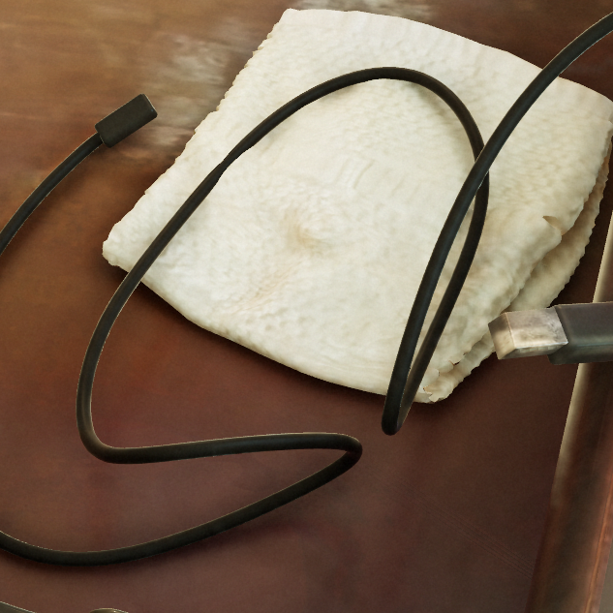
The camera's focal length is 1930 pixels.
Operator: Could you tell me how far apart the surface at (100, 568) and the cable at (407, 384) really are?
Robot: approx. 104 mm
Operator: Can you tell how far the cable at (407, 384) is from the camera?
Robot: approx. 557 mm
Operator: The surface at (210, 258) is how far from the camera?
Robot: approx. 621 mm
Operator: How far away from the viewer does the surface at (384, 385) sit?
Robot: approx. 596 mm
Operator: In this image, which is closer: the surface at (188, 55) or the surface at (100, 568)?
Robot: the surface at (100, 568)
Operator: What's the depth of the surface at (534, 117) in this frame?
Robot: approx. 651 mm
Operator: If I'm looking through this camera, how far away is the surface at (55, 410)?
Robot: approx. 599 mm
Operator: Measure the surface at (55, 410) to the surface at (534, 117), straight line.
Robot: approx. 189 mm
